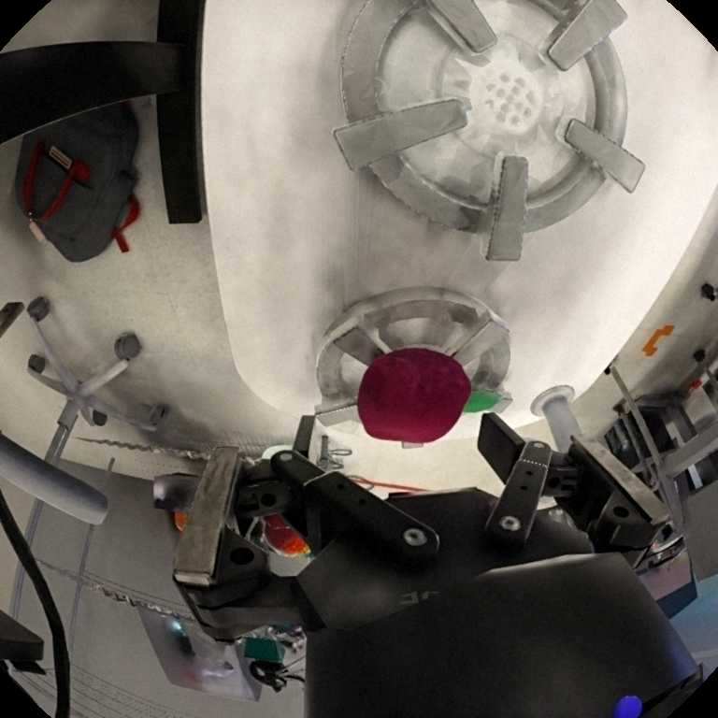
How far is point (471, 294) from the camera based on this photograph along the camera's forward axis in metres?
0.176

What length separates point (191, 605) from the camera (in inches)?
2.18

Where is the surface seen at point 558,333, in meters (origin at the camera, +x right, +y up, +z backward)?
(0.139, 0.018, -0.198)

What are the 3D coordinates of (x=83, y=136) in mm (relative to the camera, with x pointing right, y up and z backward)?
(-492, 398, -332)

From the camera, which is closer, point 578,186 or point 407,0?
point 407,0

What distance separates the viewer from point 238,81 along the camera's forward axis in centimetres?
9.2

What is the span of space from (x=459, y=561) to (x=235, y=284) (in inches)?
6.51

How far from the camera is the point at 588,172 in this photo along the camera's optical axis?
0.107 metres

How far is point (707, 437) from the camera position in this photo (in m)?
0.510

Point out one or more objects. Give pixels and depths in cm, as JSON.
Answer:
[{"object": "backpack", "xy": [76, 178], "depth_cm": 38.8}, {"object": "gray rounded bar", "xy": [45, 486], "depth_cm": 47.4}, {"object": "pink plush beet", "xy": [399, 388], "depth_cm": 12.5}]

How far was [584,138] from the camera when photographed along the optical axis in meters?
0.086

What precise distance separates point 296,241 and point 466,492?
13.3cm

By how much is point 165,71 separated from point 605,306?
586 millimetres

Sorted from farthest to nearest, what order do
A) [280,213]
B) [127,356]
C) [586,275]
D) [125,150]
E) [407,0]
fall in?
[127,356] > [125,150] > [586,275] > [280,213] > [407,0]

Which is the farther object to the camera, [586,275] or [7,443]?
[7,443]

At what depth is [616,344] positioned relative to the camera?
206 millimetres

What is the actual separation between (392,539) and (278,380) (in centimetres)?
17.6

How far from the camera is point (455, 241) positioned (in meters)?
0.152
